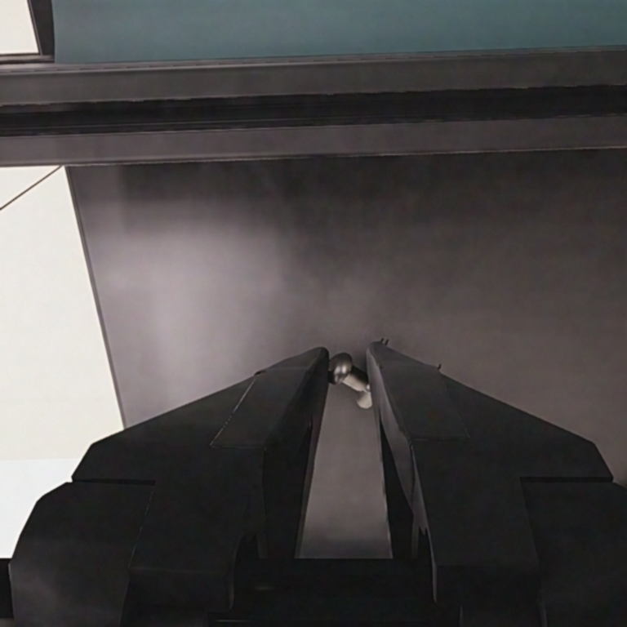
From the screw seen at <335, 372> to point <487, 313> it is 5 cm.
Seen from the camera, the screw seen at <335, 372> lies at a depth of 16 cm.
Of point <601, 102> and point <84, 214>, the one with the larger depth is point <84, 214>.
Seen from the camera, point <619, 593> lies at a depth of 7 cm.
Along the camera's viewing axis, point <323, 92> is 14 cm out.
